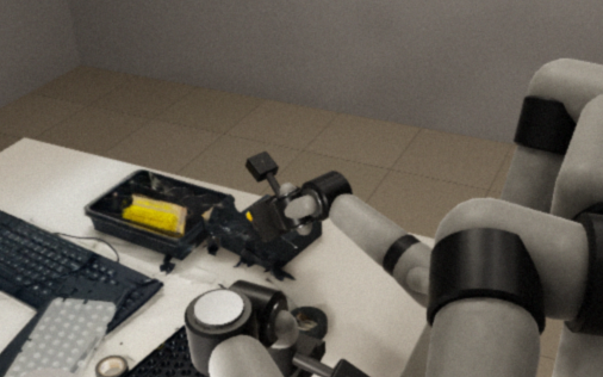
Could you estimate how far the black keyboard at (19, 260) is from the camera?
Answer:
~133 cm.
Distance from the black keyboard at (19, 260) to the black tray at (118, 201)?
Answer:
~22 cm.
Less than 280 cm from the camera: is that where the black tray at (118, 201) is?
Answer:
Yes.
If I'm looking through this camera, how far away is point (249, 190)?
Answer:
~293 cm.
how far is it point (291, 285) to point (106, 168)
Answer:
~60 cm.
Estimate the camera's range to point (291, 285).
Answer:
~127 cm.
